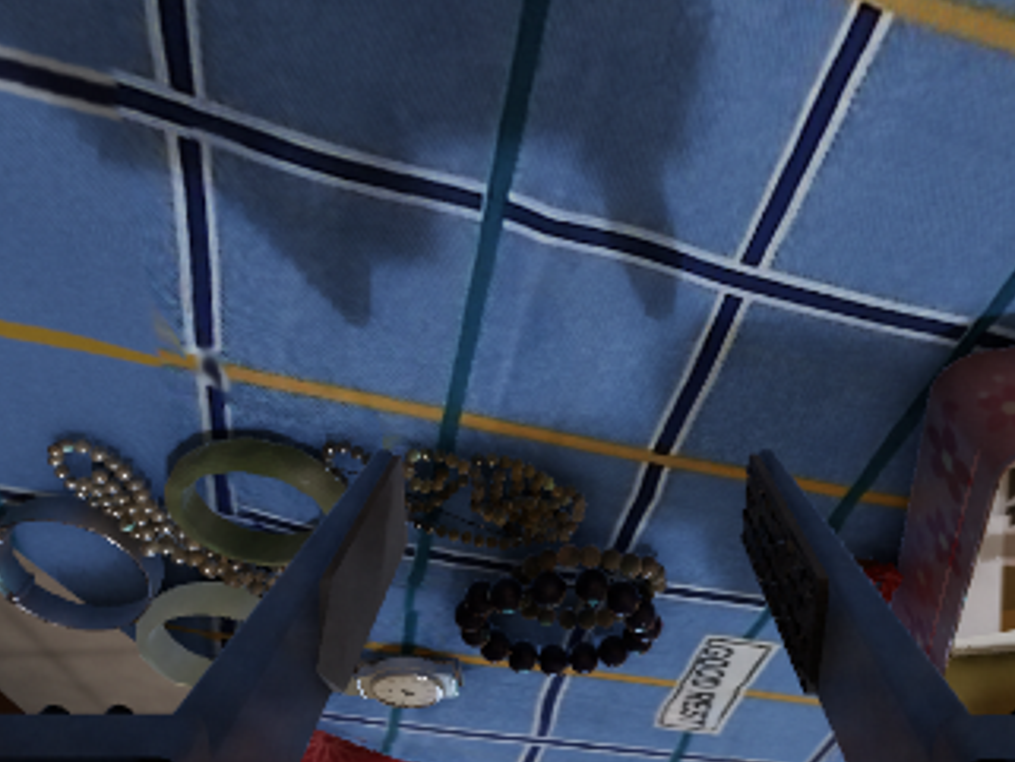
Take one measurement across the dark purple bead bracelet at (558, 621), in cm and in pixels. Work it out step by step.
True size: about 8.5 cm
Edge pixels: (461, 631), (657, 612)
Size in pixels = sqrt((657 - 461)^2 + (631 - 612)^2) = 197 px
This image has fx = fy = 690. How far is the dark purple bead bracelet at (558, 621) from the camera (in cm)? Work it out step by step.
Distance = focal length * true size / size in pixels = 690 * 8.5 / 197 = 29.8 cm
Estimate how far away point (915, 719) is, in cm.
8.9
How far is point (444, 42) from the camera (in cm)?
16.4
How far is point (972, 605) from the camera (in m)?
0.310
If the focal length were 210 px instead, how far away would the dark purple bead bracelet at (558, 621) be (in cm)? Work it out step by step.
Distance = focal length * true size / size in pixels = 210 * 8.5 / 197 = 9.1 cm
